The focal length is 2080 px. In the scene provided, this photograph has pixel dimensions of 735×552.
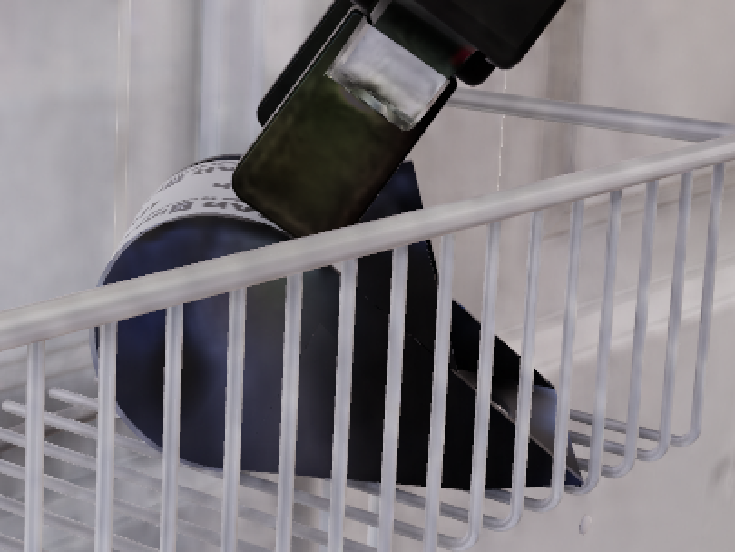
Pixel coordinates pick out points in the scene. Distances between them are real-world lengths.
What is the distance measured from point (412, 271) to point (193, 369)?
0.04m

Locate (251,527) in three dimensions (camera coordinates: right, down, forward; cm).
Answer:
(-2.8, 6.0, 49.9)

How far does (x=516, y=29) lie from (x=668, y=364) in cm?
10.4

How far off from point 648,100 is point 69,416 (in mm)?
259

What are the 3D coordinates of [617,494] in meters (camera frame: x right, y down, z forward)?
(0.078, 0.068, 0.648)

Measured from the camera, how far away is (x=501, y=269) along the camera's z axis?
58.7 cm

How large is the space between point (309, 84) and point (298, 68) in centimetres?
7.5

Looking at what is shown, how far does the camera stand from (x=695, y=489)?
692mm

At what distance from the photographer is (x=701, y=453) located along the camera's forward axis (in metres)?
0.69

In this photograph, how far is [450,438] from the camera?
14.76 inches

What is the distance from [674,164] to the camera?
37.6 centimetres

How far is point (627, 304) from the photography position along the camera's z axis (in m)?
0.64

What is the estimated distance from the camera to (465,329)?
425mm

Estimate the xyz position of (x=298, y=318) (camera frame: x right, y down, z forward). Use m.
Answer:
(-0.010, 0.006, 0.301)

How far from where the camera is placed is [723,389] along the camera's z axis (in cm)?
69.5

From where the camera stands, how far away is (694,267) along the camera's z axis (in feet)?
2.24
